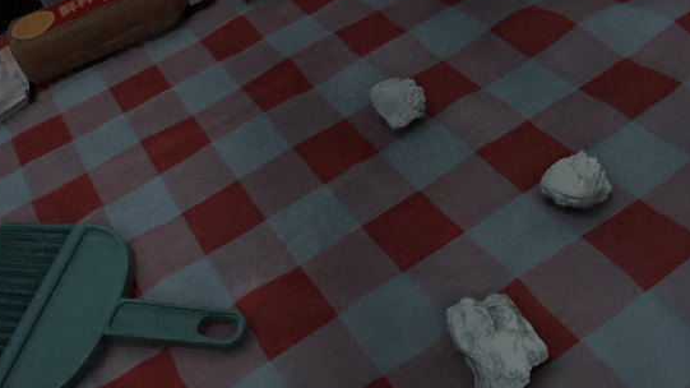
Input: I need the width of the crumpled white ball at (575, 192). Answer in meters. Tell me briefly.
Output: In reality, the crumpled white ball at (575, 192) is 0.033 m wide.
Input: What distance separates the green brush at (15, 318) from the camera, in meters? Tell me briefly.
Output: Seen from the camera, the green brush at (15, 318) lies at a depth of 0.409 m.
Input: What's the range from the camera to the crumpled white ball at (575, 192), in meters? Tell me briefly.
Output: The distance between the lens and the crumpled white ball at (575, 192) is 0.366 m.
